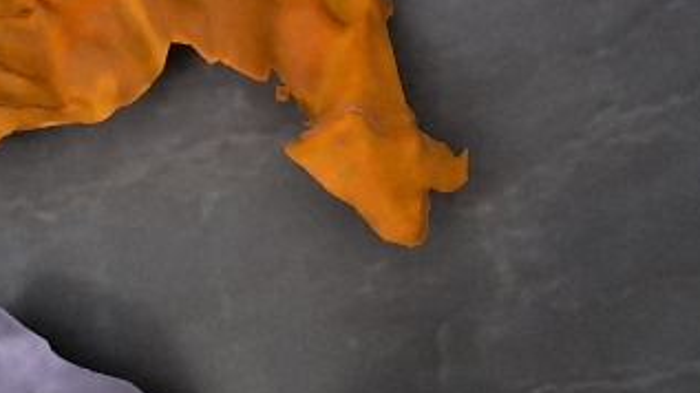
Find the depth of pixel 546,1. (in centimeters) Answer in a sentence.
I'd estimate 12.2 cm.
Tell me how far into the scene the orange paper scrap at 91,5 sits, measured from the camera. (in centimeters) Answer in a sentence.
The orange paper scrap at 91,5 sits about 10.7 cm away.
Between the orange paper scrap at 91,5 and pixel 120,354, what's the distance in centimeters? Tell me briefly.
Just about 6.4 cm.
depth from camera for pixel 288,338
(in centimeters) Answer in a sentence.
Its depth is about 12.1 cm.
